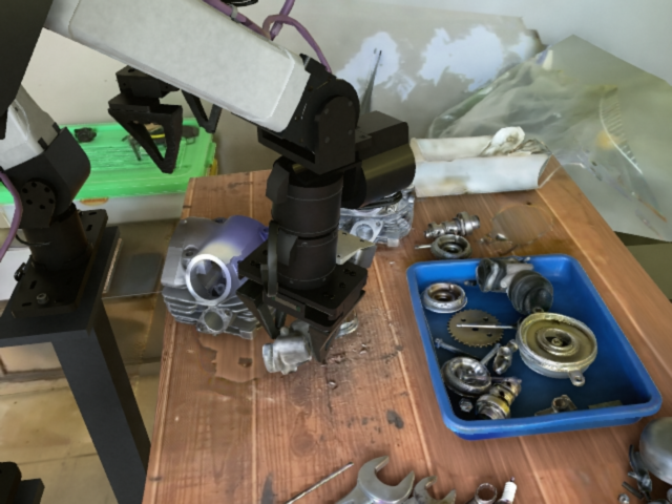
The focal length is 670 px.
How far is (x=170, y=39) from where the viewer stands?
394 mm

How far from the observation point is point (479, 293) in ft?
2.46

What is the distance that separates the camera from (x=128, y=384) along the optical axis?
95.3cm

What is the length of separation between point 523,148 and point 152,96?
1.782 ft

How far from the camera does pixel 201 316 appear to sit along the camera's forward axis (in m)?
0.71

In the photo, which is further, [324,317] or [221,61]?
[324,317]

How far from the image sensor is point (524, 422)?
560mm

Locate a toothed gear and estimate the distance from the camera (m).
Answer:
(473,337), 0.687 m

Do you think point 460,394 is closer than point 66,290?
Yes

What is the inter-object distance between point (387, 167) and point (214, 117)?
10.04 inches

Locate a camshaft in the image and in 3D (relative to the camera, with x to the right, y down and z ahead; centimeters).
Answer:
[489,405], at (13.3, 13.3, 58.3)

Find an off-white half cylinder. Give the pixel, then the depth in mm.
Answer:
(489, 168), 907 mm

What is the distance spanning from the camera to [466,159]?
91.8cm

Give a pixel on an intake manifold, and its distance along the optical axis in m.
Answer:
[530, 292], 0.691 m

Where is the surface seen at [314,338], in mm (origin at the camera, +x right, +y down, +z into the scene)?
(-19, 77, 600)

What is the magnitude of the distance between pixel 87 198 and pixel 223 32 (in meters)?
1.35

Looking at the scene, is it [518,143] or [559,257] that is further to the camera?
[518,143]

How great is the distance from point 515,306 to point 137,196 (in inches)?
47.41

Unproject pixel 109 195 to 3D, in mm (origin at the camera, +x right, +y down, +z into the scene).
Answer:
(-557, -138, 1660)

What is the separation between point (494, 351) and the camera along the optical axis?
664 millimetres

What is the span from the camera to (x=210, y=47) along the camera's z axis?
41.3 centimetres
